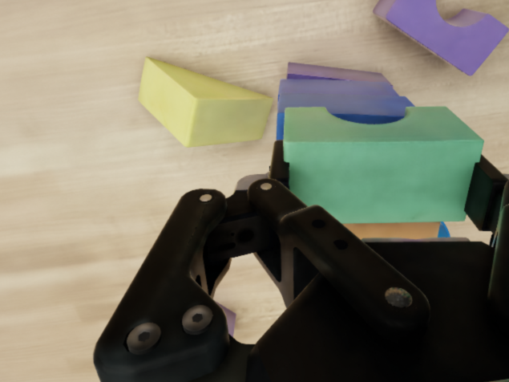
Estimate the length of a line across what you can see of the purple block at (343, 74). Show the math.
Actual size: about 7.6 cm
Edges: (287, 70), (386, 78)
Size in the image = sqrt((386 - 287)^2 + (78 - 70)^2) = 99 px
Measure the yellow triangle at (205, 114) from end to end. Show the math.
Actual size: about 10.2 cm
Edges: (138, 92), (263, 133)
Size in the image = sqrt((263 - 138)^2 + (133 - 92)^2) = 132 px
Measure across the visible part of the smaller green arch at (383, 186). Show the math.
Actual size: about 4.1 cm
Edges: (383, 123), (384, 223)
Size in the image = sqrt((384 - 383)^2 + (223 - 123)^2) = 100 px
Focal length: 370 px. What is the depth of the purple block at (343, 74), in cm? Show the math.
Depth = focal length * actual size / size in the image = 370 * 7.6 / 99 = 28.4 cm
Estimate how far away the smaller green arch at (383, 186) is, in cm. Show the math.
Depth = focal length * actual size / size in the image = 370 * 4.1 / 100 = 15.2 cm
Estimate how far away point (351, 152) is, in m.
0.14
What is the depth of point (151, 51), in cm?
27.9
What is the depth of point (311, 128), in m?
0.15
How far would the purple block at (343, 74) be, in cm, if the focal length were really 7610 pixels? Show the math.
Depth = focal length * actual size / size in the image = 7610 * 7.6 / 99 = 584.2 cm
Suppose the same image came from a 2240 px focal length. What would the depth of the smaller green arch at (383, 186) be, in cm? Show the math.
Depth = focal length * actual size / size in the image = 2240 * 4.1 / 100 = 91.8 cm
